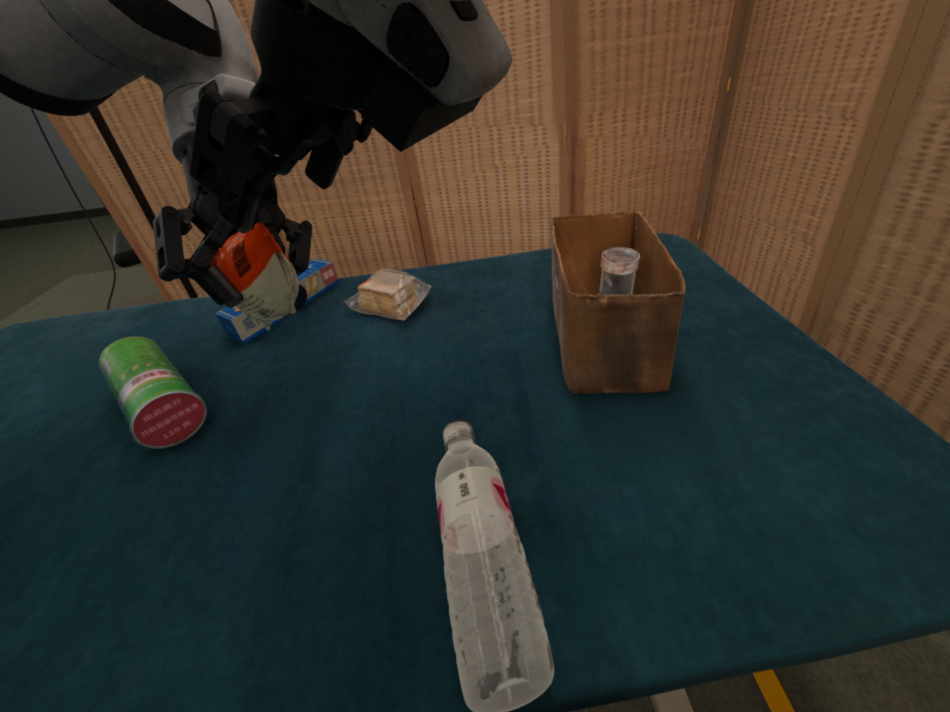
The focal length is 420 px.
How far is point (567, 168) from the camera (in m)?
1.09
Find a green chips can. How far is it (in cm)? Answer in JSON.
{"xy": [139, 356], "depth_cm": 55.4}
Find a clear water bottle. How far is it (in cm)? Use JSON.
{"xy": [499, 651], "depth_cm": 26.0}
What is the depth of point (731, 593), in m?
0.33
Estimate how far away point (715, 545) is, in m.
0.36
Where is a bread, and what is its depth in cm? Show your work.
Location: (379, 289)
Edge pixels: (383, 316), (391, 269)
Size in pixels = sqrt((391 - 383)**2 + (316 - 269)**2) = 48 px
Real size ~ 8.6 cm
Depth = focal length * real size / size in pixels = 420 * 8.6 / 48 = 75.2 cm
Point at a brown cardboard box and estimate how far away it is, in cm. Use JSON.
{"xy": [644, 325], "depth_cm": 45.4}
